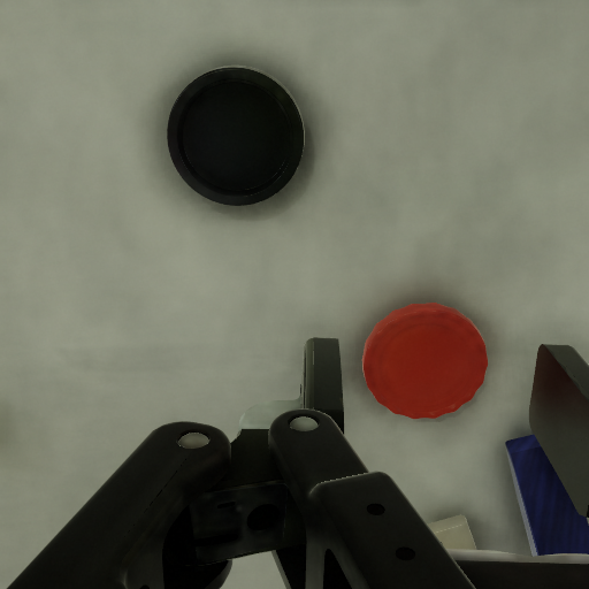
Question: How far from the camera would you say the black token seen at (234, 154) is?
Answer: 167 mm.

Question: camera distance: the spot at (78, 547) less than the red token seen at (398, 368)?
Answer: Yes.

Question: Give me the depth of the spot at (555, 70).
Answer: 164 mm.

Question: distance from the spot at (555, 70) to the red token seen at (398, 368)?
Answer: 82 mm.

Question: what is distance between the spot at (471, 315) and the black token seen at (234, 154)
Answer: 75 mm.

